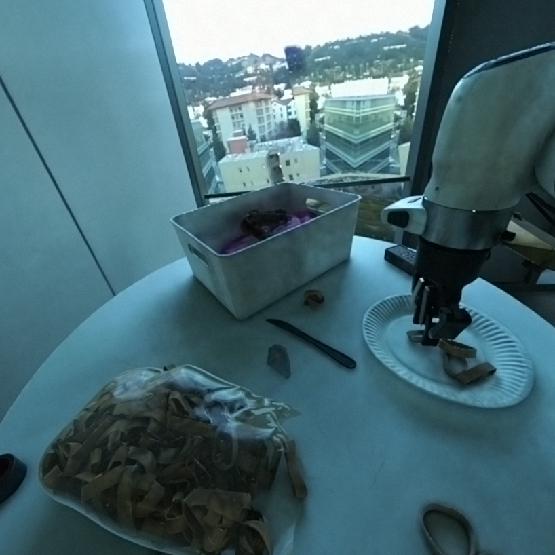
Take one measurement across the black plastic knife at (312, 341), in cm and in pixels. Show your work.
Actual span ≈ 17.4 cm
Edge pixels: (273, 318), (356, 366)
Span in pixels = √((356 − 273)² + (366 − 318)²) = 96 px
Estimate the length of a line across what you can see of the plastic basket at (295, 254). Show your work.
Actual span ≈ 43.4 cm
Edge pixels: (193, 274), (360, 199)
Span in pixels = √((360 − 193)² + (274 − 199)²) = 183 px
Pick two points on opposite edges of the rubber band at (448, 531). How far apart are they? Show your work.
Actual span ≈ 4.4 cm
Edge pixels: (427, 542), (468, 521)
Span in pixels = √((468 − 427)² + (542 − 521)²) = 46 px
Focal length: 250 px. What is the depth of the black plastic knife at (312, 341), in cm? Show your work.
Depth = focal length × actual span / span in pixels = 250 × 17.4 / 96 = 45.3 cm
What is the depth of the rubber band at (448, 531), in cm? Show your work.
Depth = focal length × actual span / span in pixels = 250 × 4.4 / 46 = 23.9 cm
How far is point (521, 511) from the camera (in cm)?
24.7
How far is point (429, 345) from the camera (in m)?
0.39
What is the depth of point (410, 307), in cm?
48.3
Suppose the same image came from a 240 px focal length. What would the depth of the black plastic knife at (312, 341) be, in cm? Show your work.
Depth = focal length × actual span / span in pixels = 240 × 17.4 / 96 = 43.5 cm
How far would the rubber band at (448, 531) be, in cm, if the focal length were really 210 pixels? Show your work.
Depth = focal length × actual span / span in pixels = 210 × 4.4 / 46 = 20.1 cm
